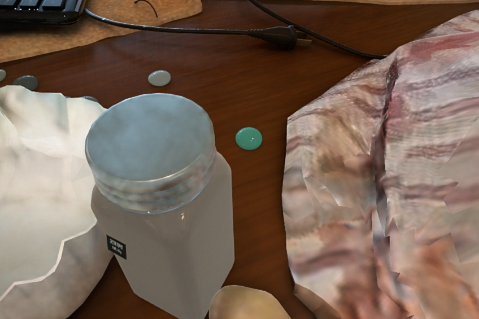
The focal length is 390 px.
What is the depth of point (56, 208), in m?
0.238
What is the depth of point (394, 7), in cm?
40.3
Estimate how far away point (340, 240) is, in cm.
21.1
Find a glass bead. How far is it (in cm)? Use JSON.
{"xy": [162, 75], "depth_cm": 31.9}
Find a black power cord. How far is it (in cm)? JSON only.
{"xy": [288, 42], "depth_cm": 34.4}
